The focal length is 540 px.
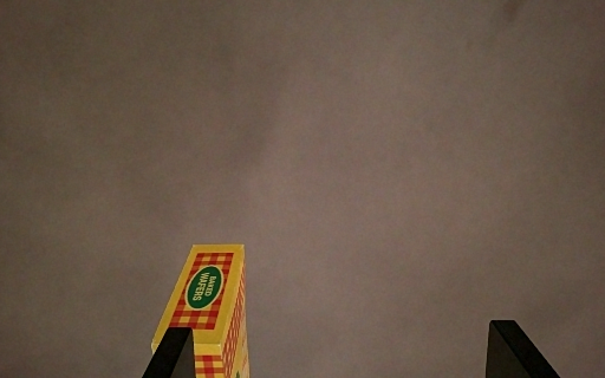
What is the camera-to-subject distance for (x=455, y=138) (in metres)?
0.54

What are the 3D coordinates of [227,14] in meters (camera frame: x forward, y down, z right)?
(0.481, -0.157, -0.067)

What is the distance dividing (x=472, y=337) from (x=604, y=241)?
19.2cm

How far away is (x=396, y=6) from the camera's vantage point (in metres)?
0.48

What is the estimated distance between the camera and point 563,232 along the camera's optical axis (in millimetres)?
593

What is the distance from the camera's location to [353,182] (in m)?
0.56

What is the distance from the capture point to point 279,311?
65.2 centimetres

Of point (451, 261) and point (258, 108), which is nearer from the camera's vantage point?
point (258, 108)

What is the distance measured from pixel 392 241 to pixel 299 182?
0.422ft

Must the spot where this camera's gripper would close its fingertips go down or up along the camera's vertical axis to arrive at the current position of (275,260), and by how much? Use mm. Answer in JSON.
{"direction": "down", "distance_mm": 36}

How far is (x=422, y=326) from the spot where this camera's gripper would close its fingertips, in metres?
0.53

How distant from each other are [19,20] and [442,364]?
0.62 meters

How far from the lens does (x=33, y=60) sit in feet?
1.65

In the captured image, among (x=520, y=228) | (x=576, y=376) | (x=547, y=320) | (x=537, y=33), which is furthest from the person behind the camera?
(x=576, y=376)

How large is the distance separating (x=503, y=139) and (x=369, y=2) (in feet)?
0.64

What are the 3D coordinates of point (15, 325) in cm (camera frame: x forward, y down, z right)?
(66.6, 17.0, -35.7)

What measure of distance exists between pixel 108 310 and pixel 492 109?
0.50 metres

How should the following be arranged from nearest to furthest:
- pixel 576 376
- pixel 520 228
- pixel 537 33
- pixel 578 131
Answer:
pixel 537 33 → pixel 578 131 → pixel 520 228 → pixel 576 376

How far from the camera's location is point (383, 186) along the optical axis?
566mm

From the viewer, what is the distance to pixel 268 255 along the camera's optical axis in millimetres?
611

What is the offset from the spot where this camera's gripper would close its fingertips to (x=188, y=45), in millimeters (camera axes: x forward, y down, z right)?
(328, -179, -117)

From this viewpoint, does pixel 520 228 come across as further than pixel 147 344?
No

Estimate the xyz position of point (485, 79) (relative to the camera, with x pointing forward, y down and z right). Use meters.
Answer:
(0.509, -0.104, 0.174)

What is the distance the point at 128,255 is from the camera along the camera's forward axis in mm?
613

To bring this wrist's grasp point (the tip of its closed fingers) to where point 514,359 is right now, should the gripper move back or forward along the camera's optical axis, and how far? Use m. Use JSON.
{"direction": "back", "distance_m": 0.031}

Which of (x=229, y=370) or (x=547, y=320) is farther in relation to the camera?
(x=547, y=320)

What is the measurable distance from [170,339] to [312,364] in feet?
1.92
